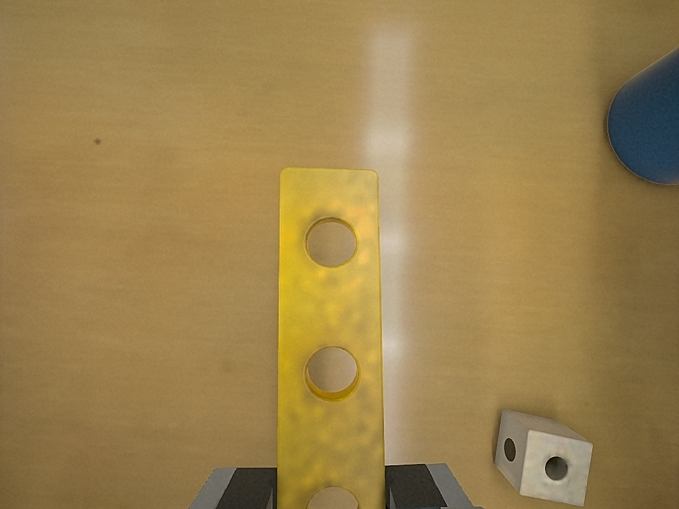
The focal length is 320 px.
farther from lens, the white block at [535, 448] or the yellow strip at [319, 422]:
white block
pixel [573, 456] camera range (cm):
15.1
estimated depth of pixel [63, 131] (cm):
18.3
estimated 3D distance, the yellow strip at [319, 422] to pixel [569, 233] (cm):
18.1
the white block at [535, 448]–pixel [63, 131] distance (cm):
29.6
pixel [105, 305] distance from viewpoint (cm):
17.7
